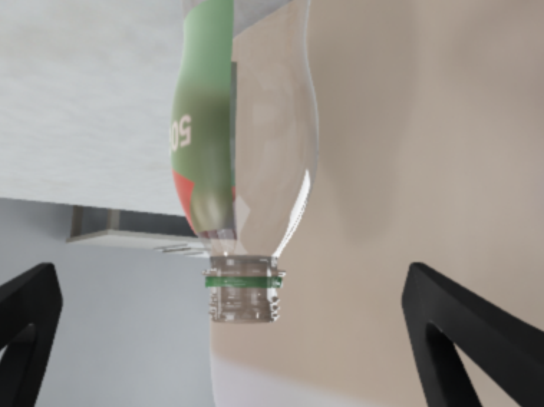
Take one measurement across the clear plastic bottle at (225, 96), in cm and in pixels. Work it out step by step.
Real size ≈ 5.7 cm
Edge pixels: (173, 96), (315, 96)
Size in pixels = 315 − 173 = 142 px
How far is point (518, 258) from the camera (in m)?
0.163
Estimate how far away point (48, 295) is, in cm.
10.6
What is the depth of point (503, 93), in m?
0.173
